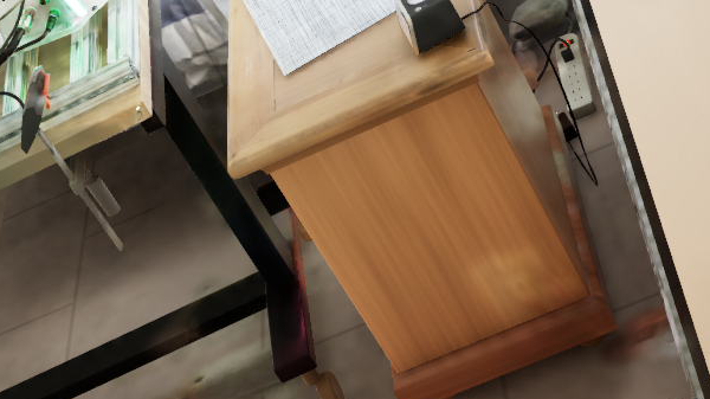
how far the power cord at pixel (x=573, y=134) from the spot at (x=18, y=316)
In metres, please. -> 1.30
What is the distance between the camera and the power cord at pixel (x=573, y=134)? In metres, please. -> 3.33
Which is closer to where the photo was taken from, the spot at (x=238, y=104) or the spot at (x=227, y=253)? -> spot at (x=238, y=104)
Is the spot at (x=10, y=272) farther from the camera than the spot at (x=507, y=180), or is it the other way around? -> spot at (x=10, y=272)
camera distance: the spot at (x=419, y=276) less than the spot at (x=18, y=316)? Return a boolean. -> True
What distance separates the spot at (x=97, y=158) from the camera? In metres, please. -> 4.17
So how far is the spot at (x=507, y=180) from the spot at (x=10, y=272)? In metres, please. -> 1.66
